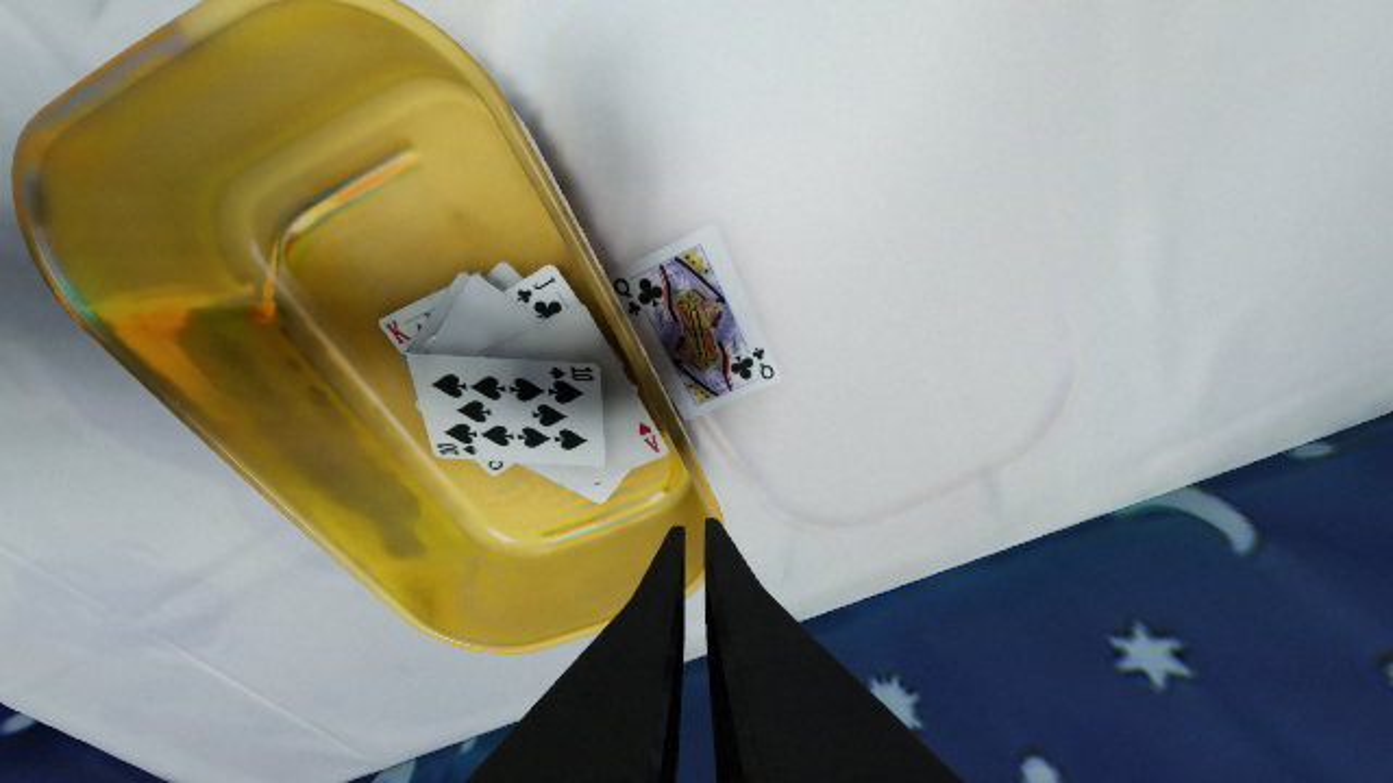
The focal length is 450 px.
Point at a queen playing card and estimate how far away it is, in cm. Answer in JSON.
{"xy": [699, 346], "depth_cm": 22.6}
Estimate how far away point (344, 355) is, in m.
0.220
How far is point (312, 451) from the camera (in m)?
0.201
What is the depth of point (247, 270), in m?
0.196
